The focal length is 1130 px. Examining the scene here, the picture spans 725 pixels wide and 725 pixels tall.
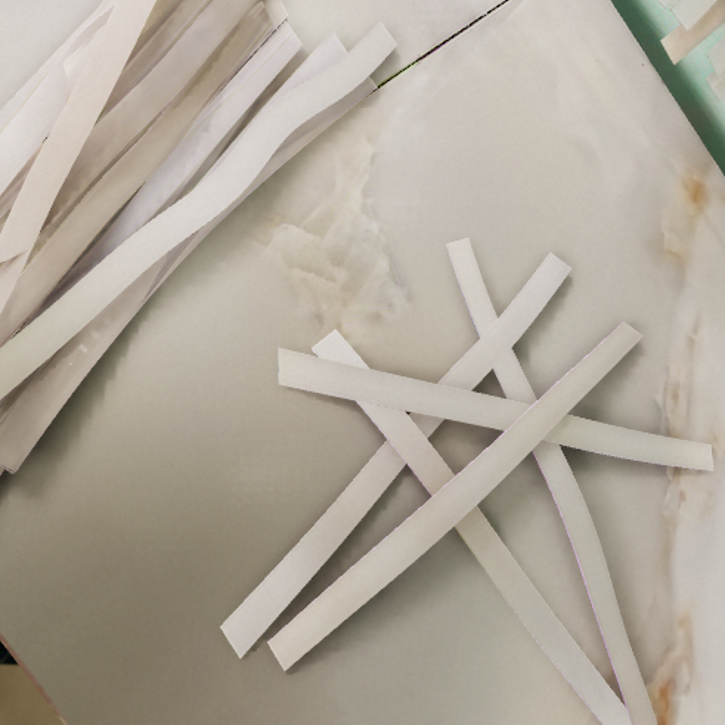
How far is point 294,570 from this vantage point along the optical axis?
0.576m

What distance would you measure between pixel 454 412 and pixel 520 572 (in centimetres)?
10.0

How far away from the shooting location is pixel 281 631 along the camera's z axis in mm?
568

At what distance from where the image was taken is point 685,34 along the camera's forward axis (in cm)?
71.2

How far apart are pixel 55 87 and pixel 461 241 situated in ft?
0.843

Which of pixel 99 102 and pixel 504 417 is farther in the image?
pixel 504 417

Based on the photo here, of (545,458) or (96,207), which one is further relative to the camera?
(545,458)

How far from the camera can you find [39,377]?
0.526m

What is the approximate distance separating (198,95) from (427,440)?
22.7 cm

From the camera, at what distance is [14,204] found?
1.736ft

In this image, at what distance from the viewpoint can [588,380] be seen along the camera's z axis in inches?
27.73

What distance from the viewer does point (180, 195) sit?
59.1cm

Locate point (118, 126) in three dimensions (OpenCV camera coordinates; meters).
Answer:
(-0.123, -0.119, 0.567)

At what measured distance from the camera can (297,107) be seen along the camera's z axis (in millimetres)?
633

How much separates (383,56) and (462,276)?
0.466 ft

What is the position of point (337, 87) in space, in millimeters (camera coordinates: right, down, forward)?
(-15, -159, 653)

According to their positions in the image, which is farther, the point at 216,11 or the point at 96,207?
the point at 216,11
